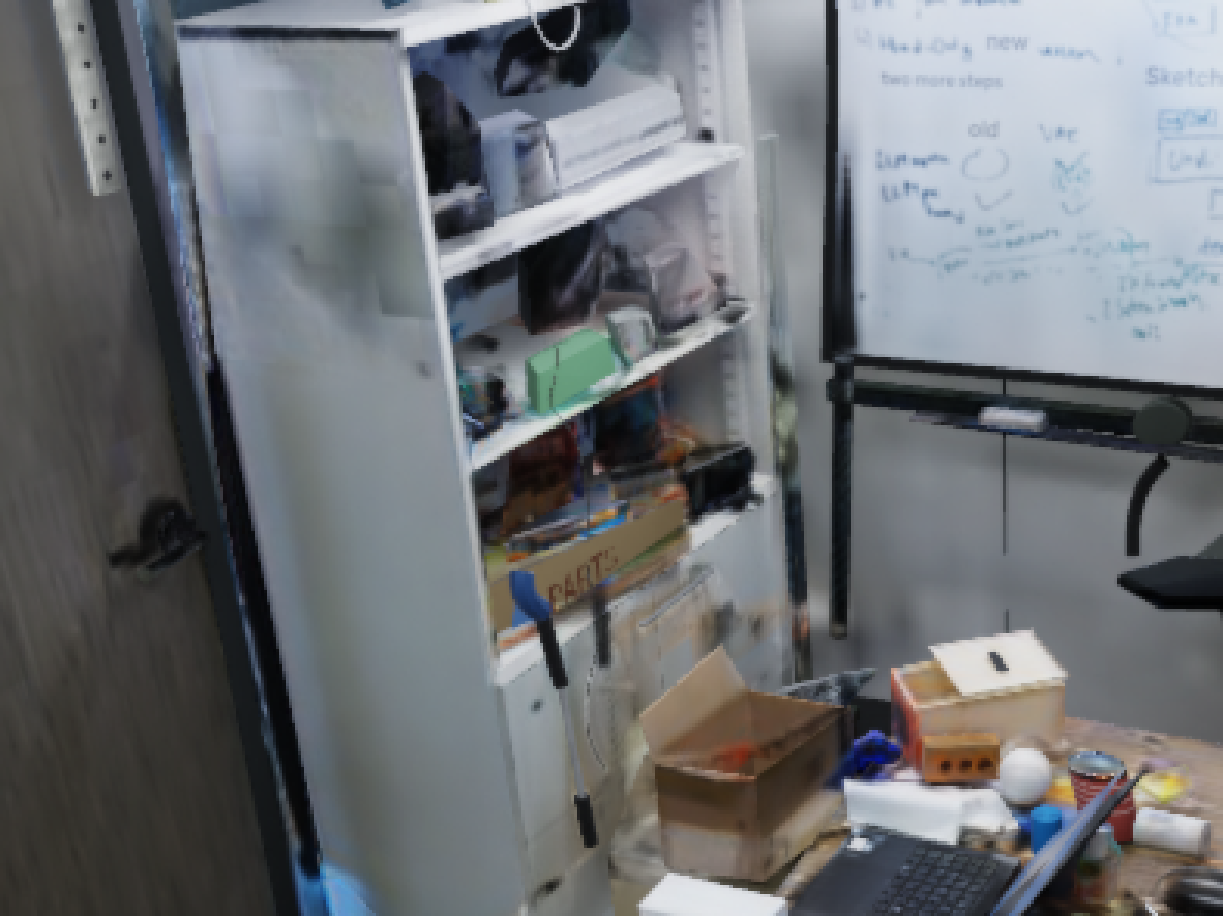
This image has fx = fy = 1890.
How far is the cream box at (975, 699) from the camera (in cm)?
254.9
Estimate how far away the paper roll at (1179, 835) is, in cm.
220.1
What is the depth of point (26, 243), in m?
2.519
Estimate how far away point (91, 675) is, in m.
2.733
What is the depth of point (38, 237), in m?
2.536
